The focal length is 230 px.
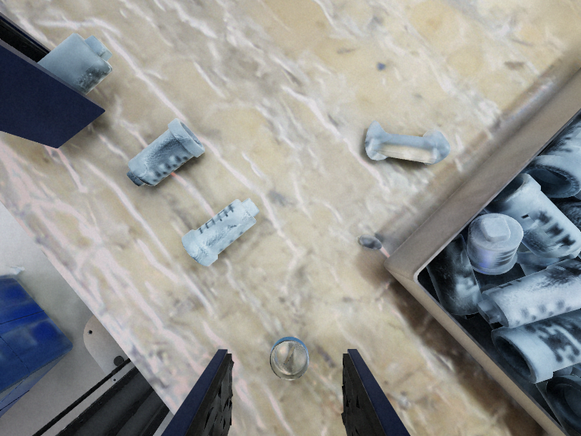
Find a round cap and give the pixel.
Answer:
(296, 361)

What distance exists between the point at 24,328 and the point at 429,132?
1492 mm

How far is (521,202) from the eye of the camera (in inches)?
2.97

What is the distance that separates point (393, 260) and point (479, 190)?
43 millimetres

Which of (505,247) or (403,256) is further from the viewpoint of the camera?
(403,256)

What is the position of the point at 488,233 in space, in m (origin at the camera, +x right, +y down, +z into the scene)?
(0.065, 0.005, 0.074)

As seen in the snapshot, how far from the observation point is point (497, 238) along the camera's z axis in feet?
0.241

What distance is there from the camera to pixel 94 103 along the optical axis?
9.3 centimetres

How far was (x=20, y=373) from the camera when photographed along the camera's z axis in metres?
0.808

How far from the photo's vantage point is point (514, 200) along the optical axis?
0.076 m

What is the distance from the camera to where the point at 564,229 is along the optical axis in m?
0.076

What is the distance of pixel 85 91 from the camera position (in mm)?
94

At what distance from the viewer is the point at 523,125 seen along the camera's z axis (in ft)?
0.354

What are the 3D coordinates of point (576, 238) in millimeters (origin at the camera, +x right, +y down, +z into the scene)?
(96, 7, 76)

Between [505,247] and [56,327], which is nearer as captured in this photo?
[505,247]

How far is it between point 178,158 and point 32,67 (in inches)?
1.87

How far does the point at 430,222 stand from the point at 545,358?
5.5cm

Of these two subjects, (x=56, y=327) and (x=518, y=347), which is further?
(x=56, y=327)
